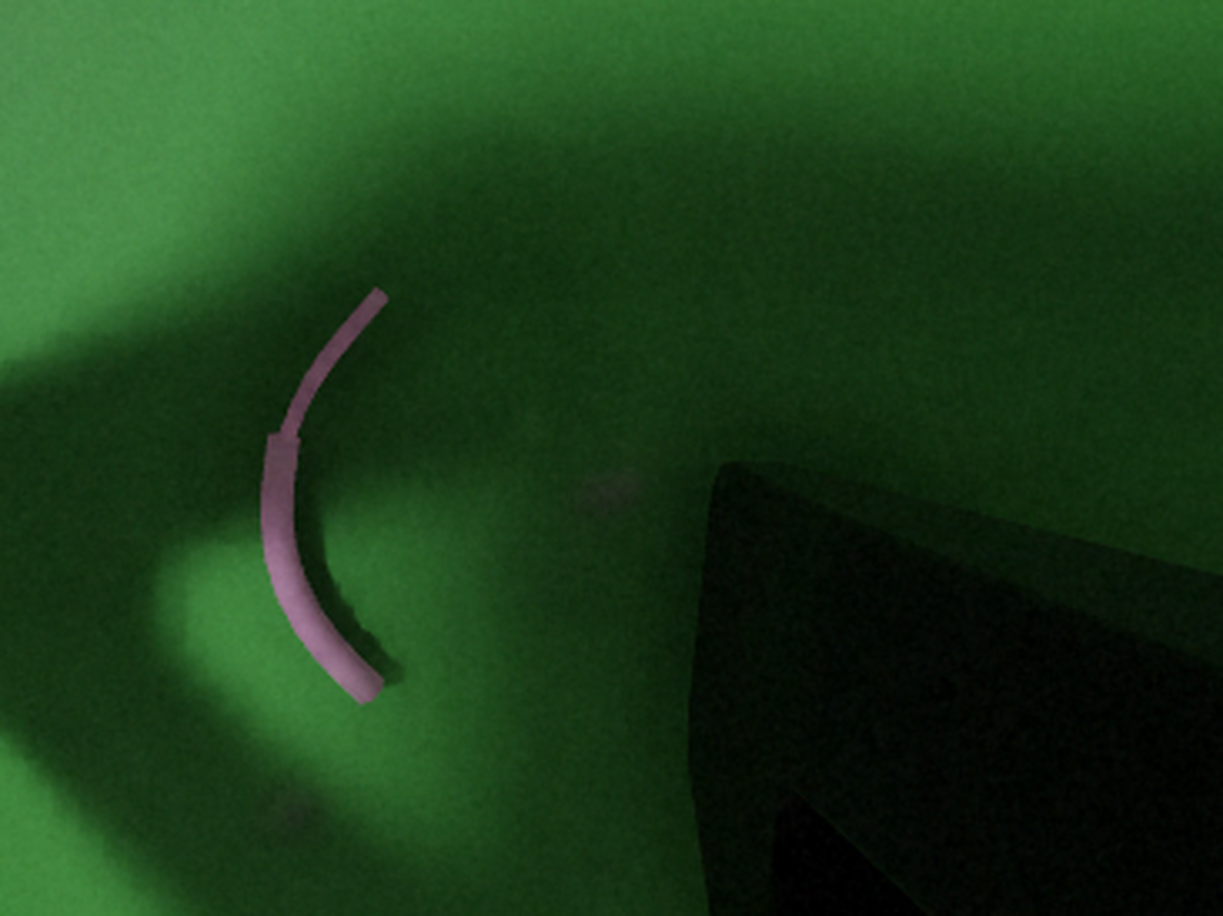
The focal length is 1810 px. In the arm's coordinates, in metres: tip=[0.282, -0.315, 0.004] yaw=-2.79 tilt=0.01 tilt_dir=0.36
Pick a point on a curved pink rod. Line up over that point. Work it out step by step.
Curved pink rod: at (295, 603)
Where the gripper would land: (276, 544)
Error right in the picture ≈ 0.001 m
Error up in the picture ≈ -0.003 m
Picture right, in the arm's axes = (cos(yaw), sin(yaw)) = (cos(-2.79), sin(-2.79)) = (-0.939, -0.344)
Picture up, in the arm's axes = (-sin(yaw), cos(yaw)) = (0.344, -0.939)
Move = error right * picture right + error up * picture up = 0.001 * (-0.939, -0.344) + (-0.003) * (0.344, -0.939) = (-0.002, 0.002) m
New position = tip + move = (0.282, -0.315) + (-0.002, 0.002) = (0.280, -0.313) m
Length of the move = sqrt((-0.002)^2 + 0.002^2) = 0.003 m
Lined up before the move (within 0.02 m)? 0.003 < 0.02, so yes
